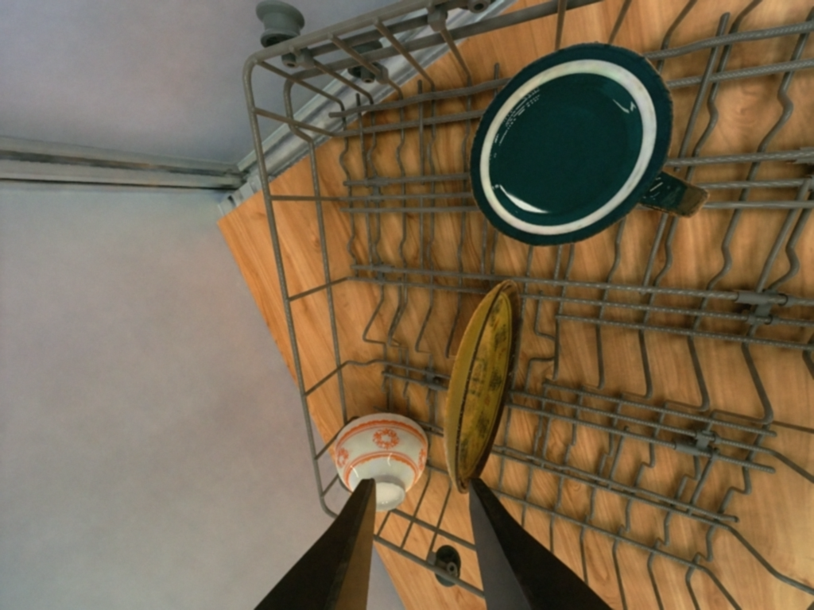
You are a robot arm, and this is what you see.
(1) how far forward must the claw go to be level with the grey dish rack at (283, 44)
Solution: Approx. 2.7 cm.
(2) Robot self-check: advance 4 cm in gripper direction; still short of the yellow brown patterned dish at (470, 433)? Return a boolean.
Solution: True
(3) Could you work out the full three-part move from my fingertips to the point at (764, 403)?
Solution: 21.4 cm to the right, 3.4 cm up and 5.0 cm forward in the gripper frame.
(4) From the wrist camera, does the yellow brown patterned dish at (470, 433) show up left or right of the gripper?
Solution: Right, I think.
(5) what sideways move puts the gripper in line with the grey dish rack?
Solution: 8.1 cm to the left, more or less.
